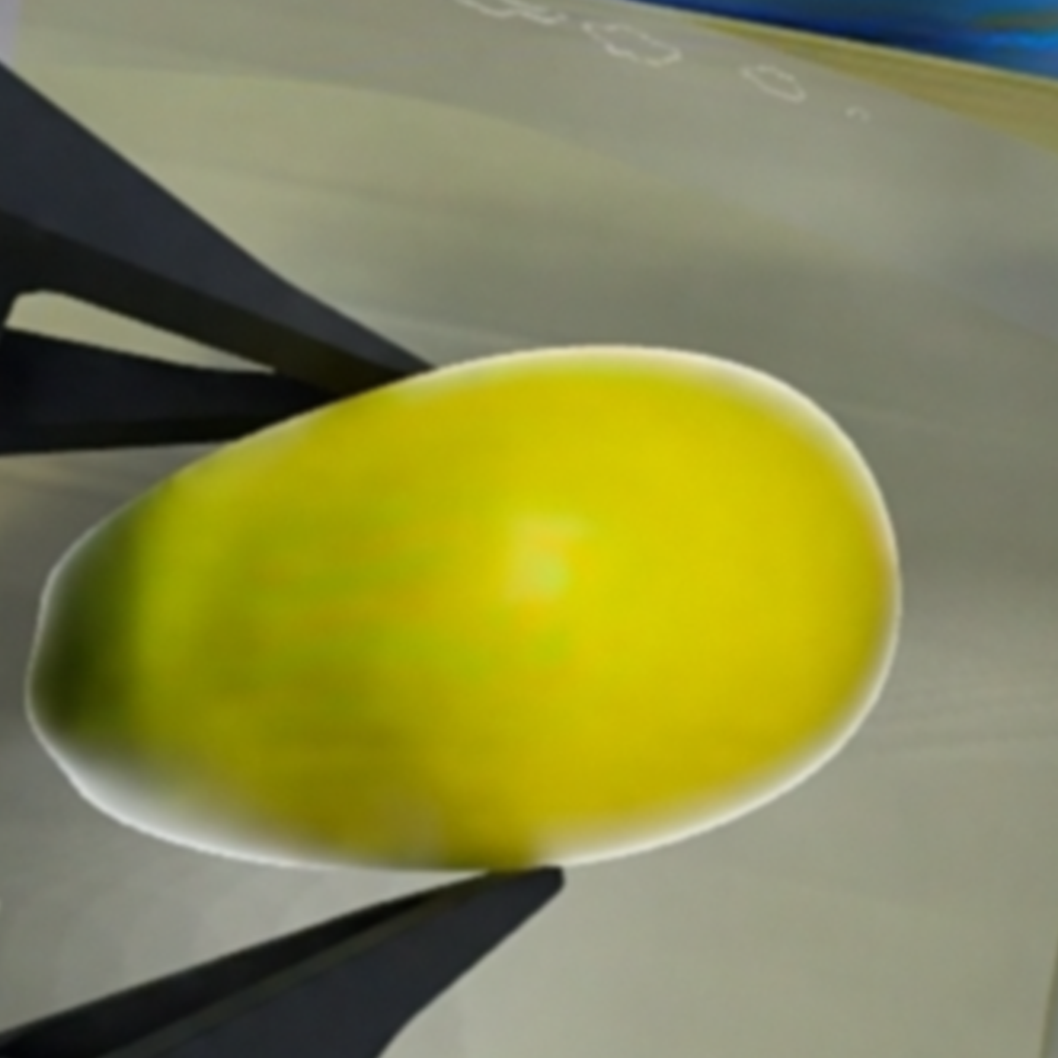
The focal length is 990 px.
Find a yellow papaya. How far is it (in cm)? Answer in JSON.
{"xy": [490, 573], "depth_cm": 10.5}
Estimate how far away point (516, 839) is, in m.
0.111
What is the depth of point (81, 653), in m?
0.116
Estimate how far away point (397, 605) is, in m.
0.105
